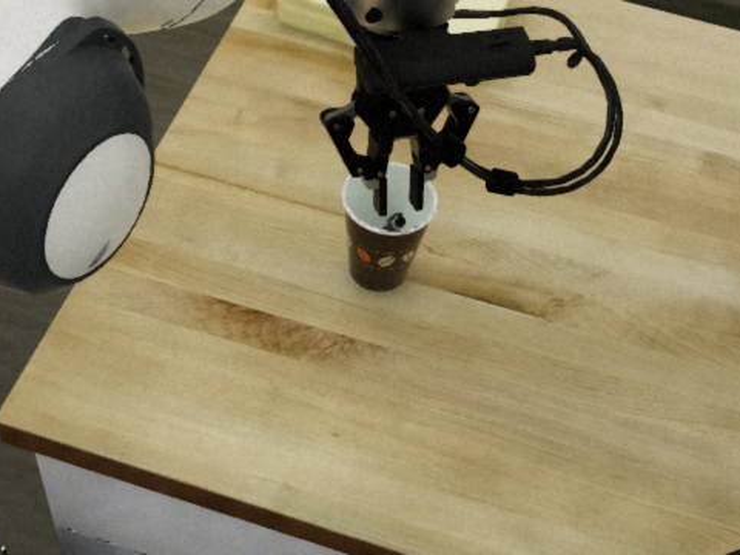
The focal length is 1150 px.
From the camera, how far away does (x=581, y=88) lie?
1340 millimetres

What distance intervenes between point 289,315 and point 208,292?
8.2 centimetres

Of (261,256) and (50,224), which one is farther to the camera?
(261,256)

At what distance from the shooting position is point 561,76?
135.0cm

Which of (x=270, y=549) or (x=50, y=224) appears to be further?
(x=270, y=549)

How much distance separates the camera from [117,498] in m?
1.05

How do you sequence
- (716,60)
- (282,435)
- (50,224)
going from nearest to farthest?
(50,224) < (282,435) < (716,60)

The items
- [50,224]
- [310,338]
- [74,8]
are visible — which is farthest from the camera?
[310,338]

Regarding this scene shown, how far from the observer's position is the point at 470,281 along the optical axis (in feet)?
3.76

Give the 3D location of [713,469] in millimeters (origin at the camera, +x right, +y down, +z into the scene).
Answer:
(309, 173, 1037)

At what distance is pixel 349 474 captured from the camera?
99.9 cm

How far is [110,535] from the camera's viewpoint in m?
1.13

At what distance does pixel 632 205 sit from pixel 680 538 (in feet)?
1.27

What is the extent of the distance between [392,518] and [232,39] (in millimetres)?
629

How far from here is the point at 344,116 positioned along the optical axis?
949 millimetres

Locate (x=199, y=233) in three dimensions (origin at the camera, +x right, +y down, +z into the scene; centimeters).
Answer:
(-17.1, -4.4, 115.1)

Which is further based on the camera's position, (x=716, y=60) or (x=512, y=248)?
(x=716, y=60)

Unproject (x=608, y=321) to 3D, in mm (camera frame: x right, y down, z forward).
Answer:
(234, 43, 1130)

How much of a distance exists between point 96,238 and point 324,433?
0.58m

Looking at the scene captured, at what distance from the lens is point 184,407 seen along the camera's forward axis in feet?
3.36

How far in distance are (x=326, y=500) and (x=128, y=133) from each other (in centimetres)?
57.2

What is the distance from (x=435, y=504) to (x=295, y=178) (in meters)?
0.40

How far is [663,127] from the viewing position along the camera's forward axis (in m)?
1.31
